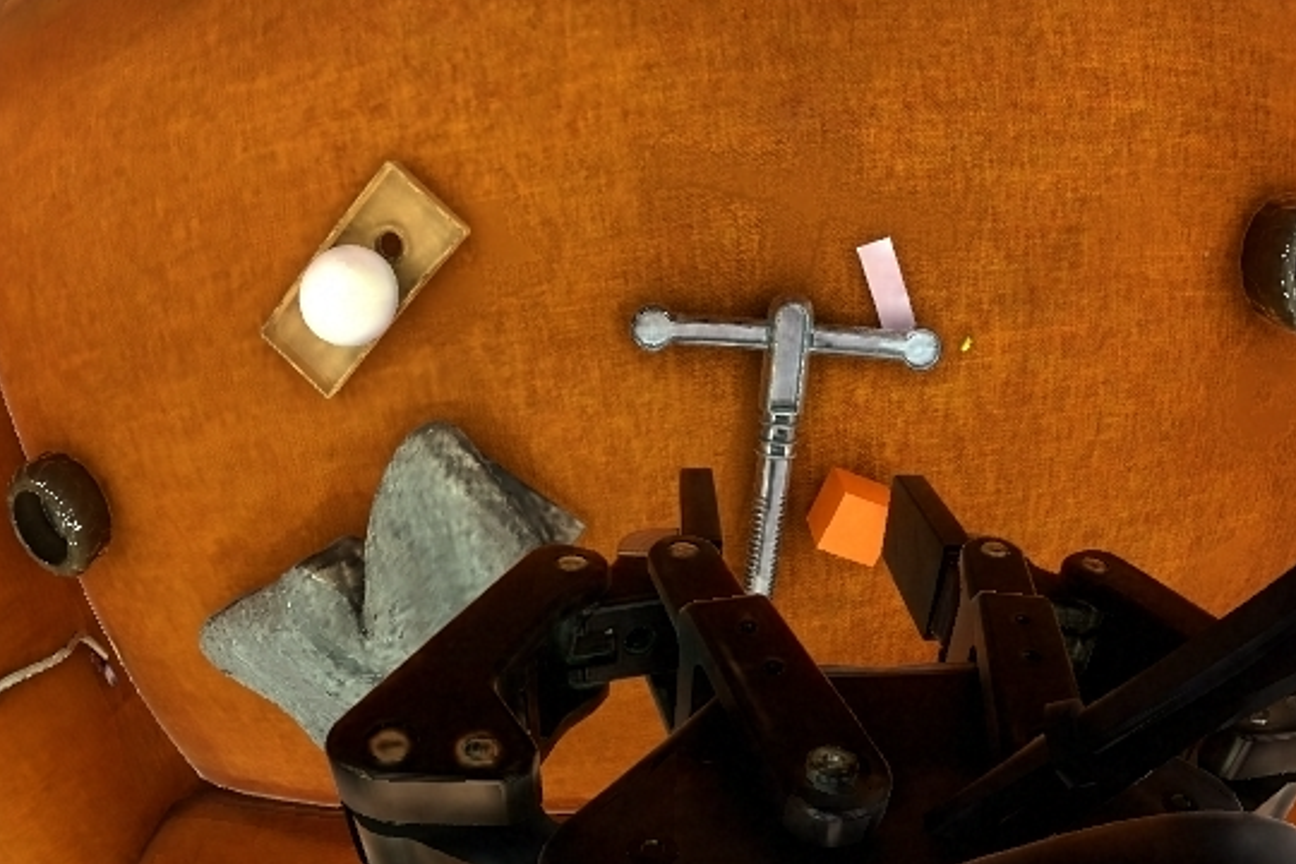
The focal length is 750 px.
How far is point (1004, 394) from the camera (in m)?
0.28
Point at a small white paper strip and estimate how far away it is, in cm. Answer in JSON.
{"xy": [896, 306], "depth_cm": 26.9}
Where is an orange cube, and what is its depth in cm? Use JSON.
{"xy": [853, 534], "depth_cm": 27.4}
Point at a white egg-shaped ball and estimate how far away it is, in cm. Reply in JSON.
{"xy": [332, 303], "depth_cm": 23.5}
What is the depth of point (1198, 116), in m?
0.24
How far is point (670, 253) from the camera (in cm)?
26.8
